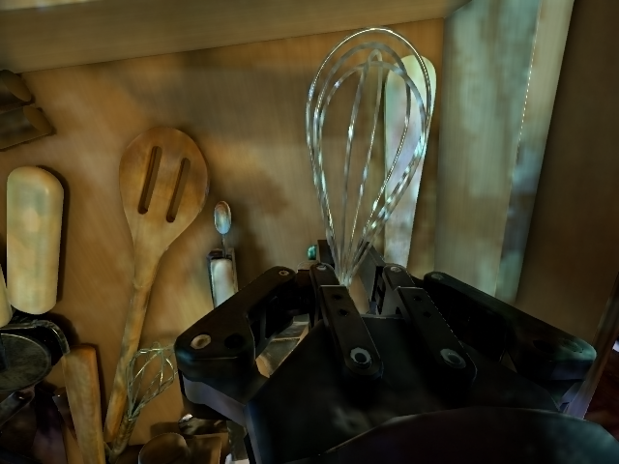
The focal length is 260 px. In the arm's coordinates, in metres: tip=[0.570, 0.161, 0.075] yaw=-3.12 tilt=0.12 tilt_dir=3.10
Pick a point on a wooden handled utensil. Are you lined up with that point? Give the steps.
Wooden handled utensil: pixel (87, 388)
Where the gripper would land: (324, 227)
Offset right in the picture ≈ -0.202 m
Offset up in the picture ≈ -0.141 m
Picture right, in the arm's axes = (cos(yaw), sin(yaw)) = (cos(-3.12), sin(-3.12)) = (-1.000, -0.022)
Picture up, in the arm's axes = (-sin(yaw), cos(yaw)) = (0.022, -1.000)
Move = offset right × picture right + offset up × picture up = -0.202 × (-1.000, -0.022) + (-0.141) × (0.022, -1.000) = (0.199, 0.145) m
New position = tip + move = (0.570, 0.161) + (0.199, 0.145) = (0.769, 0.306) m
Distance to move = √(0.199² + 0.145²) = 0.246 m
Lined up (within 0.02 m)? 0.246 ≥ 0.02, so no
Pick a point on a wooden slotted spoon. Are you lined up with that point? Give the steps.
Wooden slotted spoon: pixel (151, 231)
Where the gripper would land: (324, 227)
Offset right in the picture ≈ -0.130 m
Offset up in the picture ≈ 0.003 m
Picture right, in the arm's axes = (cos(yaw), sin(yaw)) = (cos(-3.12), sin(-3.12)) = (-1.000, -0.022)
Picture up, in the arm's axes = (-sin(yaw), cos(yaw)) = (0.022, -1.000)
Move = offset right × picture right + offset up × picture up = -0.130 × (-1.000, -0.022) + 0.003 × (0.022, -1.000) = (0.130, 0.000) m
New position = tip + move = (0.570, 0.161) + (0.130, 0.000) = (0.700, 0.161) m
Distance to move = √(0.130² + 0.000²) = 0.130 m
Lined up (within 0.02 m)? 0.130 ≥ 0.02, so no
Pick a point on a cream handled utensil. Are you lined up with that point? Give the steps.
Cream handled utensil: pixel (36, 188)
Where the gripper would land: (324, 227)
Offset right in the picture ≈ -0.191 m
Offset up in the picture ≈ 0.033 m
Picture right, in the arm's axes = (cos(yaw), sin(yaw)) = (cos(-3.12), sin(-3.12)) = (-1.000, -0.022)
Picture up, in the arm's axes = (-sin(yaw), cos(yaw)) = (0.022, -1.000)
Move = offset right × picture right + offset up × picture up = -0.191 × (-1.000, -0.022) + 0.033 × (0.022, -1.000) = (0.192, -0.029) m
New position = tip + move = (0.570, 0.161) + (0.192, -0.029) = (0.762, 0.132) m
Distance to move = √(0.192² + (-0.029)²) = 0.194 m
Lined up (within 0.02 m)? 0.194 ≥ 0.02, so no
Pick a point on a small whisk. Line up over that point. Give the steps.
Small whisk: pixel (125, 432)
Where the gripper would land: (324, 227)
Offset right in the picture ≈ -0.181 m
Offset up in the picture ≈ -0.199 m
Picture right, in the arm's axes = (cos(yaw), sin(yaw)) = (cos(-3.12), sin(-3.12)) = (-1.000, -0.022)
Picture up, in the arm's axes = (-sin(yaw), cos(yaw)) = (0.022, -1.000)
Move = offset right × picture right + offset up × picture up = -0.181 × (-1.000, -0.022) + (-0.199) × (0.022, -1.000) = (0.177, 0.203) m
New position = tip + move = (0.570, 0.161) + (0.177, 0.203) = (0.747, 0.364) m
Distance to move = √(0.177² + 0.203²) = 0.269 m
Lined up before the move (within 0.02 m)? 0.269 ≥ 0.02, so no
